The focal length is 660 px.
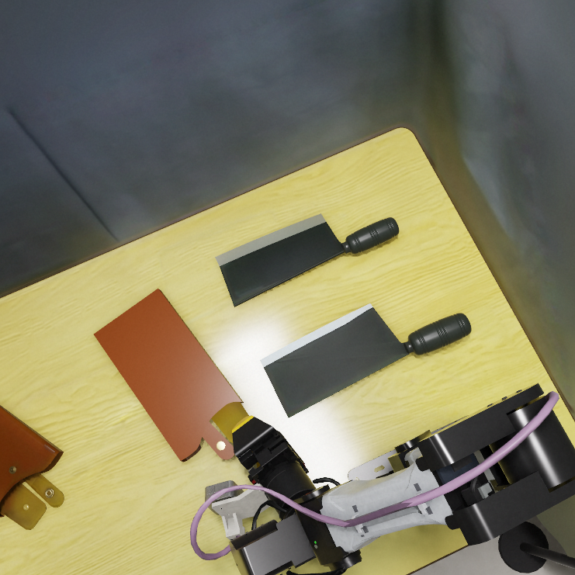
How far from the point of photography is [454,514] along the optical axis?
1.729 feet

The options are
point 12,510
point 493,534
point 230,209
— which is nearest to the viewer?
point 493,534

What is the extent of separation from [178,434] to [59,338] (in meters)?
0.237

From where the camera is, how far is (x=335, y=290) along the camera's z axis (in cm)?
99.3

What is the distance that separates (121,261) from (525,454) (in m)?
0.676

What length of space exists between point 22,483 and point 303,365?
43.6 centimetres

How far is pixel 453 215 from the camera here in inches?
40.34

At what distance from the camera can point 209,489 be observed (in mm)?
834

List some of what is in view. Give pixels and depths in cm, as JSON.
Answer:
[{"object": "reddish-brown blade guard", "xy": [142, 344], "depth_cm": 95.9}, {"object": "black cleaver", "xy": [247, 277], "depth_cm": 99.4}]

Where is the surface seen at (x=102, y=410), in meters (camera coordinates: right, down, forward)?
(-0.269, 0.180, 0.947)

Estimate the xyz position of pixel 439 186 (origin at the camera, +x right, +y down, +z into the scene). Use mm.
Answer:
(238, -157, 1038)

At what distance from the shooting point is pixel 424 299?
988 mm

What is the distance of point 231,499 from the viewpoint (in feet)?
2.662

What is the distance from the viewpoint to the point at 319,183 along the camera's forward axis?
1042 millimetres

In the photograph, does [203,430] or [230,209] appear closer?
[203,430]

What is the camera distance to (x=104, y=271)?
1.006 m

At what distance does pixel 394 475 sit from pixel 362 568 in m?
0.353

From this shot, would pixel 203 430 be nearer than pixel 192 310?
Yes
